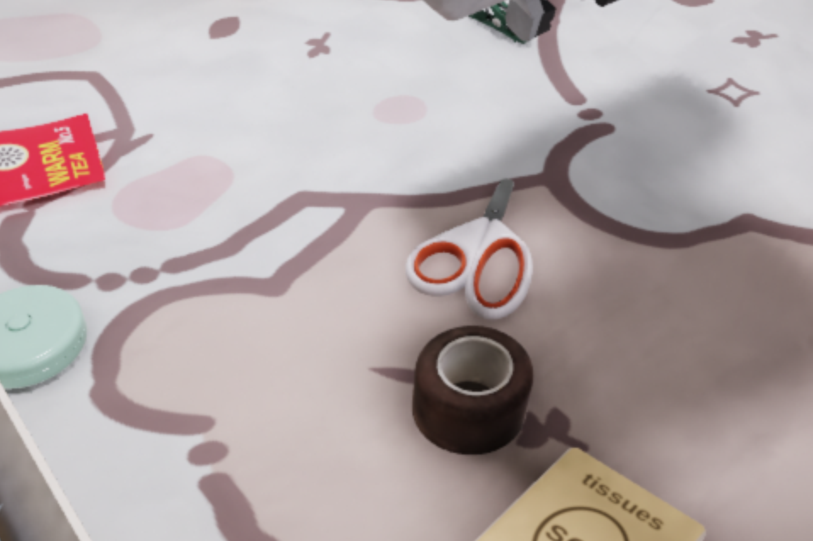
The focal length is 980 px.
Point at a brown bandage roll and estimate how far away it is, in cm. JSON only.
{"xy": [450, 358], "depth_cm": 39.4}
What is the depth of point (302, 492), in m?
0.37
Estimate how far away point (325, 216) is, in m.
0.49
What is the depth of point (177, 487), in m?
0.37
